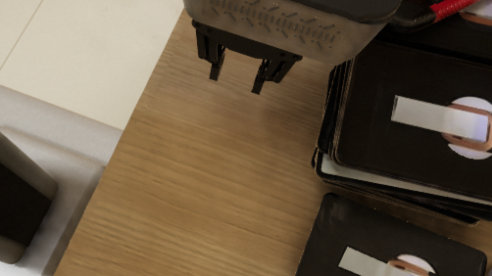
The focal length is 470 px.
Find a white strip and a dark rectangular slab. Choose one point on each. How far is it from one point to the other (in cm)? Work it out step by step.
White strip: pixel (461, 124), depth ≈ 34.5 cm
Dark rectangular slab: pixel (324, 147), depth ≈ 37.1 cm
Offset across the image ≈ 9.6 cm
Depth offset = 37.1 - 34.5 = 2.6 cm
Straight-line distance = √(offset across the image² + depth offset²) = √(9.6² + 2.6²) = 9.9 cm
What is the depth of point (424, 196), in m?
0.36
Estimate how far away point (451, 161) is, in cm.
33.9
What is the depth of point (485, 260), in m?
0.41
